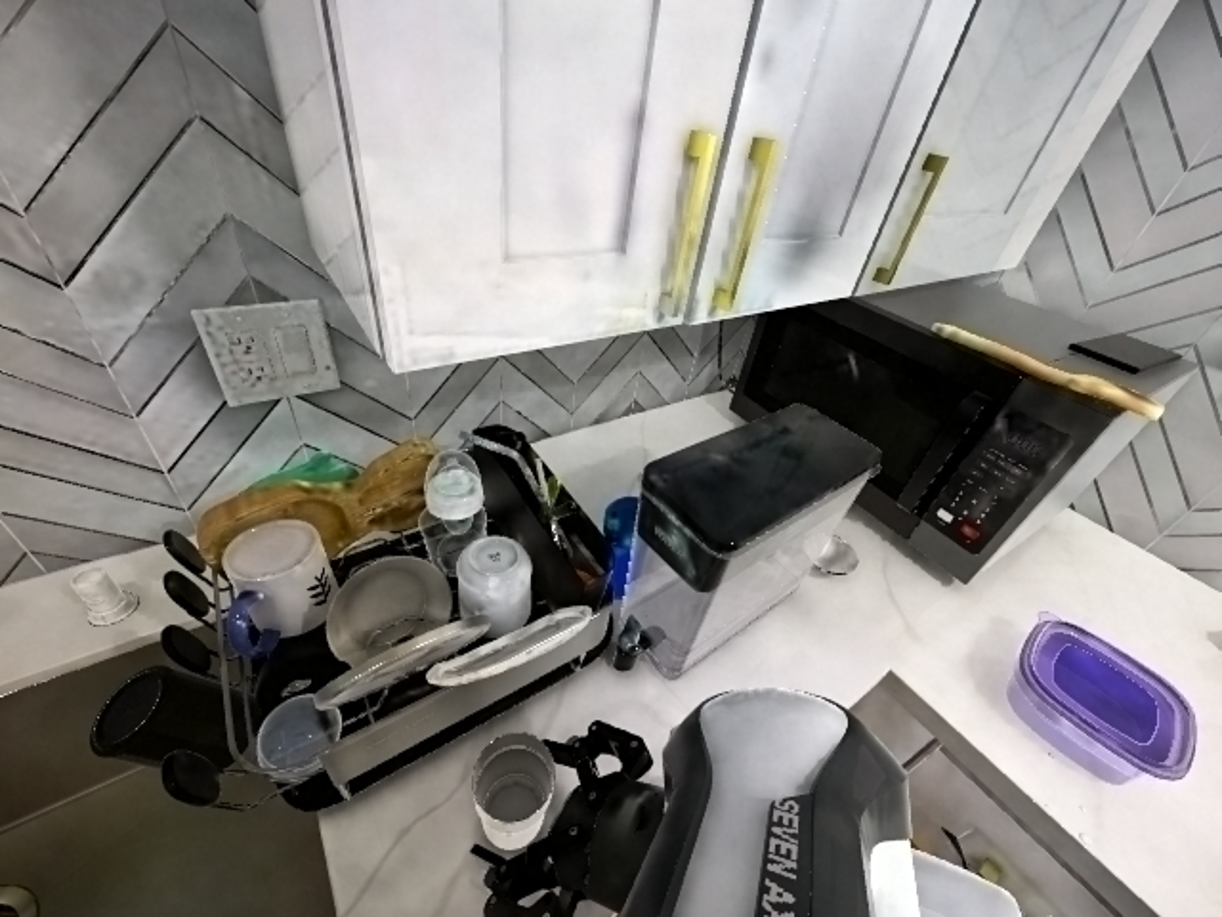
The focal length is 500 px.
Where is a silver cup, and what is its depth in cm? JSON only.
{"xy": [499, 797], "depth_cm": 47.2}
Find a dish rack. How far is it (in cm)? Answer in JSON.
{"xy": [409, 725], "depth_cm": 42.9}
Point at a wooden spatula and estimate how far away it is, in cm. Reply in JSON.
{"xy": [1054, 375], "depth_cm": 61.6}
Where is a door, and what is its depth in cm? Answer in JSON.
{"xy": [1043, 90], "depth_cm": 66.1}
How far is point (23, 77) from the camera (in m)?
0.399
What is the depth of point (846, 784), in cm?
16.7
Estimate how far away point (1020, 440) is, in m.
0.647
